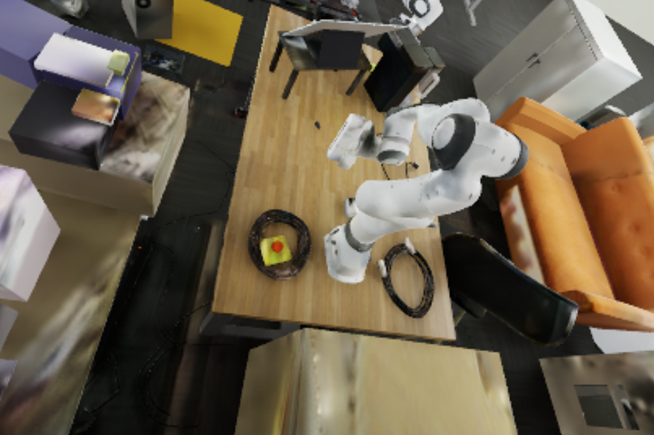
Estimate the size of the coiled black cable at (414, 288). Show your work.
Physical span ~ 26.1 cm
Edges: (389, 251), (428, 309)
Apparent span = sqrt((428 - 389)**2 + (309 - 251)**2) = 70 px
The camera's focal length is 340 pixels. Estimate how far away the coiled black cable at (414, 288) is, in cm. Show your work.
Distance = focal length * physical span / apparent span = 340 * 26.1 / 70 = 126.8 cm
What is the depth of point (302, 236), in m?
1.22
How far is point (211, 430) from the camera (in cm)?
147.9
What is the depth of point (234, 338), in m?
1.68
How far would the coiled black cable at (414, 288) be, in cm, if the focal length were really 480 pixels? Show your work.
Distance = focal length * physical span / apparent span = 480 * 26.1 / 70 = 179.0 cm
